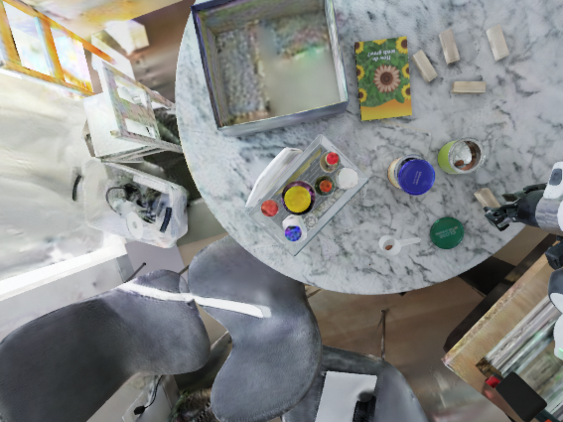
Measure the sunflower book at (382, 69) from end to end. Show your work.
Real span ≈ 19.0 cm
Edges: (380, 39), (387, 118)
Span in the image = √((387 − 380)² + (118 − 39)²) = 79 px
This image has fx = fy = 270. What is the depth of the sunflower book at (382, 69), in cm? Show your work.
Distance = focal length × real span ÷ span in the image = 270 × 19.0 ÷ 79 = 64.9 cm
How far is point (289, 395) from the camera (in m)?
0.789
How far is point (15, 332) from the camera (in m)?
0.901
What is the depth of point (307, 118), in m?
0.688
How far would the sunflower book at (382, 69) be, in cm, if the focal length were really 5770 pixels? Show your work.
Distance = focal length × real span ÷ span in the image = 5770 × 19.0 ÷ 79 = 1387.7 cm
